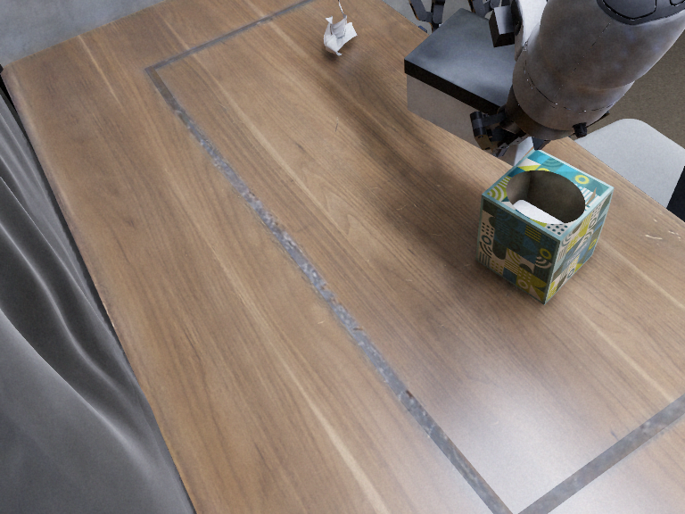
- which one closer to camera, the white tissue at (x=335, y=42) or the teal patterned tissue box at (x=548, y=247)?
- The teal patterned tissue box.
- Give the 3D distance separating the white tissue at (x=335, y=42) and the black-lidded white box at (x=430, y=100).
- 18.7 inches.
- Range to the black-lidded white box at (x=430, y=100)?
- 29.7 inches.
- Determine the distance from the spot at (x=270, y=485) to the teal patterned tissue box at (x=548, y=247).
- 16.5 inches.
